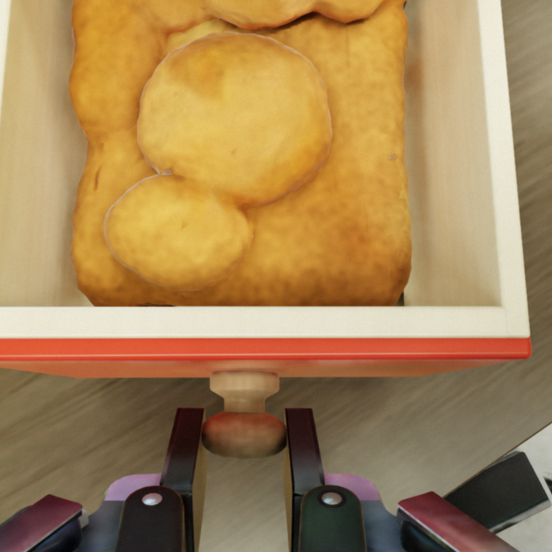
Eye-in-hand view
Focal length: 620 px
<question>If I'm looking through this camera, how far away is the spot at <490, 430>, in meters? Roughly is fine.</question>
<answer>roughly 0.22 meters</answer>
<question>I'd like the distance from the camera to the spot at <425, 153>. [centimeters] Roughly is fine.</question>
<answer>roughly 18 centimeters</answer>
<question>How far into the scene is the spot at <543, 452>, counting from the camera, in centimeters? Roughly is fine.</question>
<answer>roughly 91 centimeters</answer>
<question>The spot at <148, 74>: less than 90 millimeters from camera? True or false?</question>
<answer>false</answer>
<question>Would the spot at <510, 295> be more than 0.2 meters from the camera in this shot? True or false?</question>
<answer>false</answer>
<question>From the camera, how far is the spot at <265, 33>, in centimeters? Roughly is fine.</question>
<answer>roughly 17 centimeters</answer>
